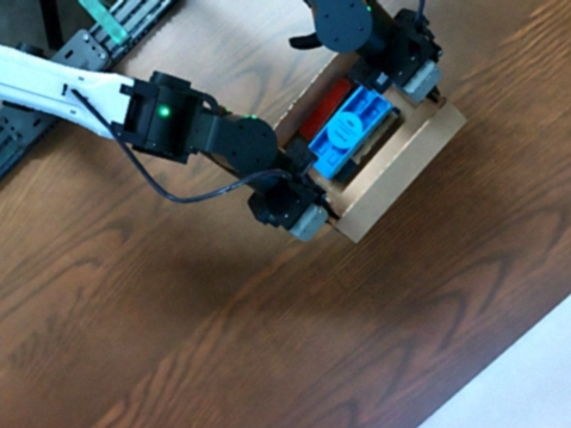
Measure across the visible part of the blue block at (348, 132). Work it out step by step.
True size ≈ 5.7 cm
Edges: (332, 118), (361, 144)
Apparent size = √((361 - 332)² + (144 - 118)²) = 39 px
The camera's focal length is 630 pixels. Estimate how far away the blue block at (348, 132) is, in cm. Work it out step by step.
Depth = focal length × true size / apparent size = 630 × 5.7 / 39 = 92.1 cm
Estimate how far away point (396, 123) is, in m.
0.957
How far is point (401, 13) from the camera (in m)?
0.744
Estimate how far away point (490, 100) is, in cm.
94.9
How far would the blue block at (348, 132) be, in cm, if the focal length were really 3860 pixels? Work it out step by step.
Depth = focal length × true size / apparent size = 3860 × 5.7 / 39 = 564.2 cm
